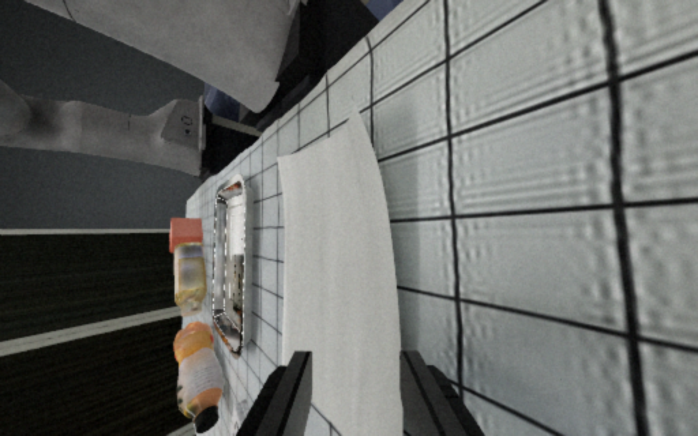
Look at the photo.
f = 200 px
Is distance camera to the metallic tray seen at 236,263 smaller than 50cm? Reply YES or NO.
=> YES.
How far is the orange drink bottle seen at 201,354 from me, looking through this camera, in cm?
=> 38.2
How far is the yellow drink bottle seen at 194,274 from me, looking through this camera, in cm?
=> 50.3
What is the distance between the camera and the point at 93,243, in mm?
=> 1068
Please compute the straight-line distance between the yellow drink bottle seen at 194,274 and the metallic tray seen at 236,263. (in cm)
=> 25.9
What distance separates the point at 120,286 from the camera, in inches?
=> 40.3
